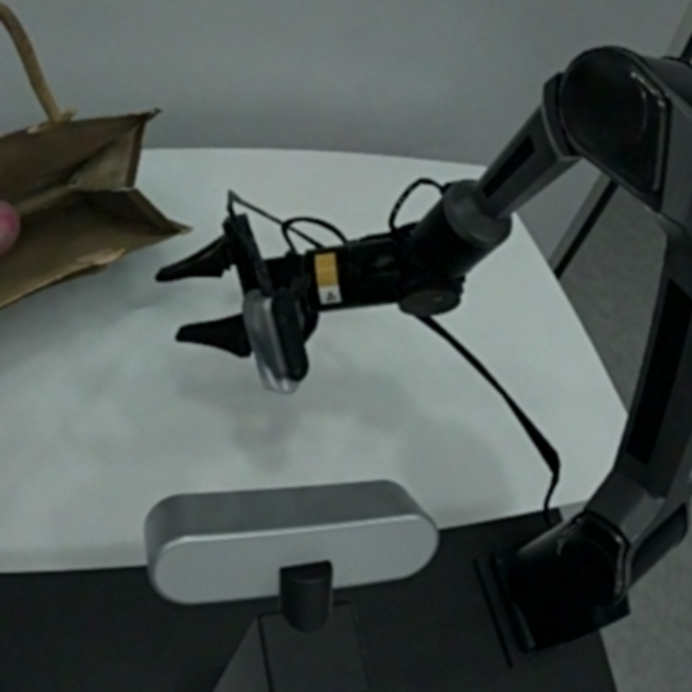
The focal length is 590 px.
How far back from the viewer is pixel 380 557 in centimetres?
17.0

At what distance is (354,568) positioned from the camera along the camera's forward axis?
168 mm

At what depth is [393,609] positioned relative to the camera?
453mm

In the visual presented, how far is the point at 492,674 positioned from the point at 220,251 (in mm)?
427

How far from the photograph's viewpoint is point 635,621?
4.471 feet

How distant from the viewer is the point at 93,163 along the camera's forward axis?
66.6cm

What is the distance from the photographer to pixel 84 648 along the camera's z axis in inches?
14.54

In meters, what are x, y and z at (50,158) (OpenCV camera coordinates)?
(-0.333, -0.222, 0.595)

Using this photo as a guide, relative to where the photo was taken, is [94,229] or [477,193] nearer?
[477,193]

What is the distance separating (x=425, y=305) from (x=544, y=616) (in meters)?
0.275

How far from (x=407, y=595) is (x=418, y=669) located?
2.55 inches

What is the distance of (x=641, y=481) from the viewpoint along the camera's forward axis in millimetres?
334

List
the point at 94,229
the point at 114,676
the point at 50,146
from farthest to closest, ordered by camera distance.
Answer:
the point at 94,229 > the point at 50,146 > the point at 114,676

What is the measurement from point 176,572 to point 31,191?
27.86 inches

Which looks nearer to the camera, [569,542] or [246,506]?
[246,506]

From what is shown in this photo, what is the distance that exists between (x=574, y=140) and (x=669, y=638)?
1621 millimetres

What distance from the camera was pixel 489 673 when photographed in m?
0.434

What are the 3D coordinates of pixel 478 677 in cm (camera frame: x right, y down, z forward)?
(11.8, 27.3, 43.0)

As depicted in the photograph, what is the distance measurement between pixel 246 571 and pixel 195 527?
0.065ft

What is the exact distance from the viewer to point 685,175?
0.248m

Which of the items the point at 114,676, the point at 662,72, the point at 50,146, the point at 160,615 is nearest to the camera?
the point at 662,72

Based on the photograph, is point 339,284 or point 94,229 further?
point 94,229

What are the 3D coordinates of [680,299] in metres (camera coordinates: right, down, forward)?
(0.181, -0.027, 0.283)
